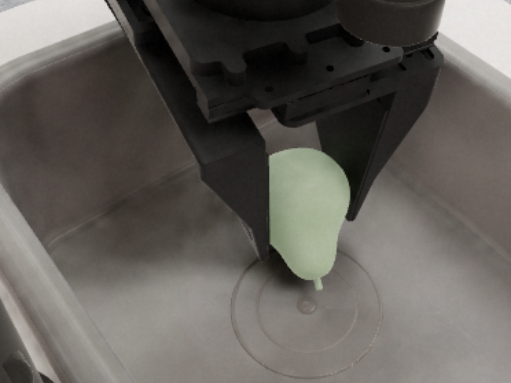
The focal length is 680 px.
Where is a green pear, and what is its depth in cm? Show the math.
Pixel: (305, 213)
Edge pixels: (309, 148), (309, 279)
Size in the image = 279 − 148 = 131 px
Physical size ≈ 4.9 cm
Distance from the camera = focal length × physical size / size in the image = 680 × 4.9 / 131 = 25.4 cm
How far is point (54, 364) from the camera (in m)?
0.170
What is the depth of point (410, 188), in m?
0.308
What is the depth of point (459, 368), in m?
0.249
